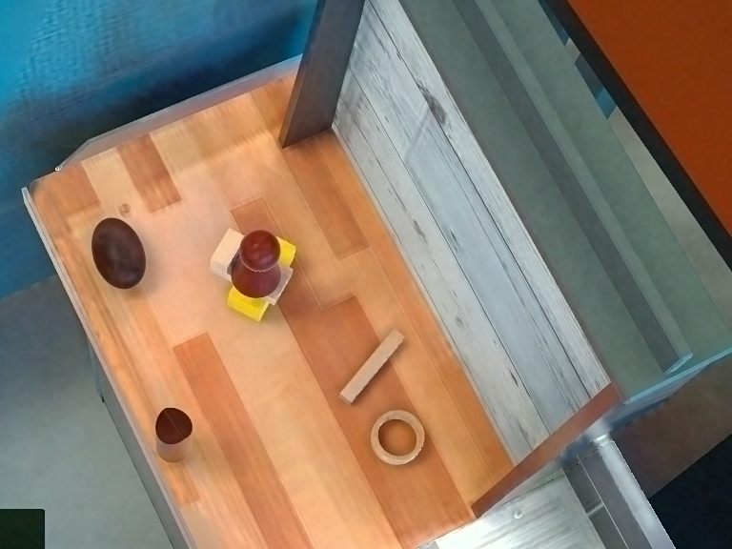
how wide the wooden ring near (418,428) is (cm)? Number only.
4.1
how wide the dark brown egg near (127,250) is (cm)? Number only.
3.9
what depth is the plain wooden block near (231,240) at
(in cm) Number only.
118.8
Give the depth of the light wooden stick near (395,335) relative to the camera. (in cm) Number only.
123.1
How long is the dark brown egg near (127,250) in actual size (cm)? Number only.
5.8
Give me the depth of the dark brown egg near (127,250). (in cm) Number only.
119.7
